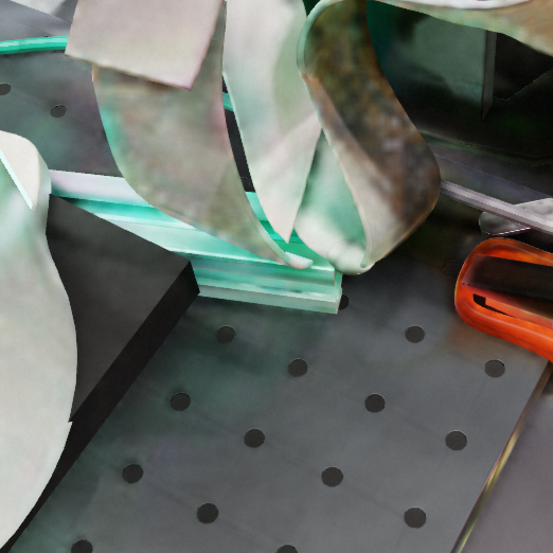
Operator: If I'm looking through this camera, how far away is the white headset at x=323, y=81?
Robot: ~29.5 cm
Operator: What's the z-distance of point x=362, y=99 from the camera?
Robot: ~31.0 cm
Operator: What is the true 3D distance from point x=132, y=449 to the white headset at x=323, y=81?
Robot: ~11.9 cm
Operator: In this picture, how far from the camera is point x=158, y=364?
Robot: ~35.0 cm
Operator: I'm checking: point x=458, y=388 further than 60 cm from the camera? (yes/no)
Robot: no
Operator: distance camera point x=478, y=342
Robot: ~34.2 cm
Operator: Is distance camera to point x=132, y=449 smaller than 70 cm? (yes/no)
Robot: yes
